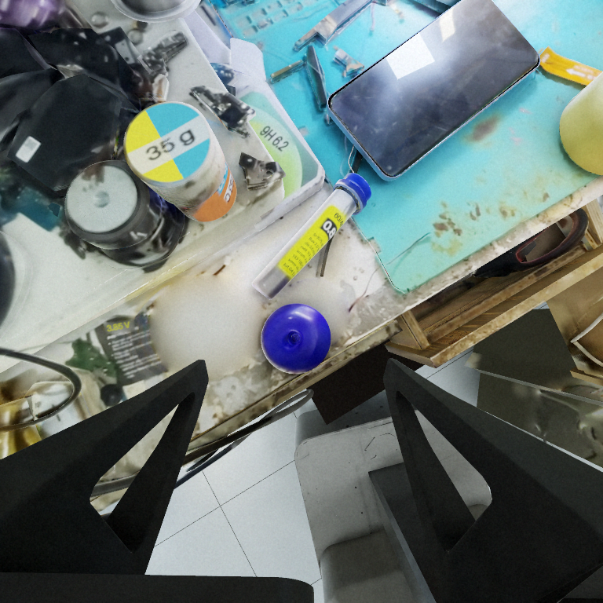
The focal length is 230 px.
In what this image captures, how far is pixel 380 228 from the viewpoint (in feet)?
0.563

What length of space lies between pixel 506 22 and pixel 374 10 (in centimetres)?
10.1

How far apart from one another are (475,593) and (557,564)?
33mm

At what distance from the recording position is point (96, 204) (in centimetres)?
10.6

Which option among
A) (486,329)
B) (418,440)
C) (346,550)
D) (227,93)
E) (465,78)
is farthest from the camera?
(346,550)

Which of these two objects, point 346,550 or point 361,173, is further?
point 346,550

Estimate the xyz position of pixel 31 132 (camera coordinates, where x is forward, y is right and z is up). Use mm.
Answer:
(116, -137, 86)

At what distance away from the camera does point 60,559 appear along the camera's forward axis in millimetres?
47

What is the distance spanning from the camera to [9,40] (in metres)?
0.118

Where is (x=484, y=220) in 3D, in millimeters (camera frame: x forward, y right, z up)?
(173, 139, 61)

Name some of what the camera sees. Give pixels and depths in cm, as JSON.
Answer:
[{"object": "black flat sheet", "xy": [80, 140], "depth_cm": 11.7}, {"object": "blue round cap", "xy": [306, 329], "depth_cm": 15.3}, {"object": "small phone component", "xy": [234, 113], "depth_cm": 13.2}, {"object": "solder tube", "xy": [274, 272], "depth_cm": 15.1}]

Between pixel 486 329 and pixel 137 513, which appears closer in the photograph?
pixel 137 513

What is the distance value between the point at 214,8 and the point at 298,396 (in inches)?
15.64

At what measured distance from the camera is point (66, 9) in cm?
12.1

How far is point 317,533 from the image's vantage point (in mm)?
610

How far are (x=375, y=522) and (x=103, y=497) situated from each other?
0.706 m

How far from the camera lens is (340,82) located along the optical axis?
0.597ft

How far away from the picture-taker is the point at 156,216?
112mm
